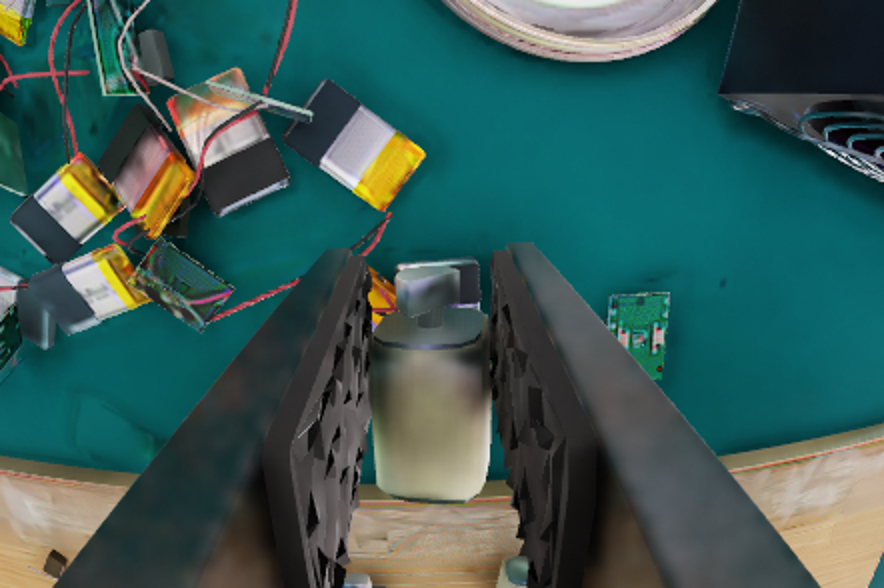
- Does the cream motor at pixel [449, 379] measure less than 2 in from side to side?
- yes
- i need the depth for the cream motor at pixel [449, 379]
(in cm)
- about 7.8 cm
